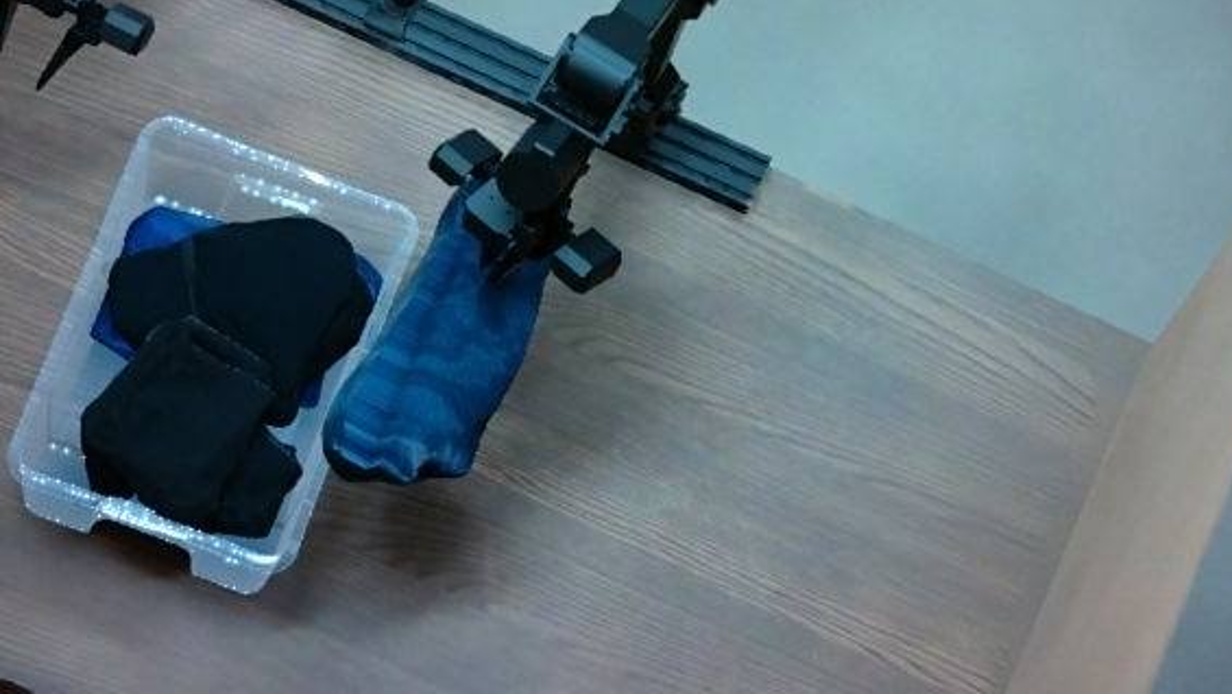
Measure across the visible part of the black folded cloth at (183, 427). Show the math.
Physical size ≈ 14.0 cm
Opposite edges: (108, 386), (242, 460)
Apparent size = sqrt((242 - 108)^2 + (460 - 386)^2) = 153 px
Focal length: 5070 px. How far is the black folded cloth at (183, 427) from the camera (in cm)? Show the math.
Distance = focal length * physical size / apparent size = 5070 * 14.0 / 153 = 463.9 cm
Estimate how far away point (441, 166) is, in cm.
447.3
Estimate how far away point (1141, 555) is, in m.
4.284
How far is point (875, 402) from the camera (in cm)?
489.8
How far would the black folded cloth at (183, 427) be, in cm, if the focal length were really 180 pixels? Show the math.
Distance = focal length * physical size / apparent size = 180 * 14.0 / 153 = 16.5 cm
